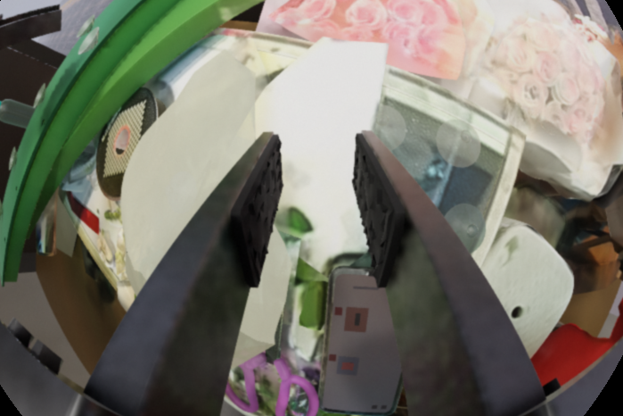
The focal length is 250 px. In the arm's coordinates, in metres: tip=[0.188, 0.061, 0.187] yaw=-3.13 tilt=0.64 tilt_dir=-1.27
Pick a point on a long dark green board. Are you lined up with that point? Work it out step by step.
Long dark green board: pixel (30, 142)
Going straight down, the gripper lands at: (345, 188)
Error right in the image ~ -0.435 m
Error up in the image ~ 0.074 m
Image right, in the arm's axes = (cos(yaw), sin(yaw)) = (cos(-3.13), sin(-3.13)) = (-1.000, -0.012)
Image up, in the arm's axes = (-sin(yaw), cos(yaw)) = (0.012, -1.000)
Move = error right * image right + error up * image up = -0.435 * (-1.000, -0.012) + 0.074 * (0.012, -1.000) = (0.436, -0.069) m
Goal = tip + move = (0.188, 0.061) + (0.436, -0.069) = (0.624, -0.008) m
Distance to move = sqrt(0.436**2 + (-0.069)**2) = 0.441 m
Lined up (within 0.02 m)? 0.441 >= 0.02, so no
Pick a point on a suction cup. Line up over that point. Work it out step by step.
Suction cup: pixel (448, 138)
Going straight down, the gripper lands at: (345, 188)
Error right in the image ~ 0.088 m
Error up in the image ~ 0.039 m
Image right, in the arm's axes = (cos(yaw), sin(yaw)) = (cos(-3.13), sin(-3.13)) = (-1.000, -0.012)
Image up, in the arm's axes = (-sin(yaw), cos(yaw)) = (0.012, -1.000)
Move = error right * image right + error up * image up = 0.088 * (-1.000, -0.012) + 0.039 * (0.012, -1.000) = (-0.088, -0.040) m
Goal = tip + move = (0.188, 0.061) + (-0.088, -0.040) = (0.100, 0.021) m
Distance to move = sqrt((-0.088)**2 + (-0.040)**2) = 0.097 m
Lined up to begin with (within 0.02 m)? 0.097 >= 0.02, so no
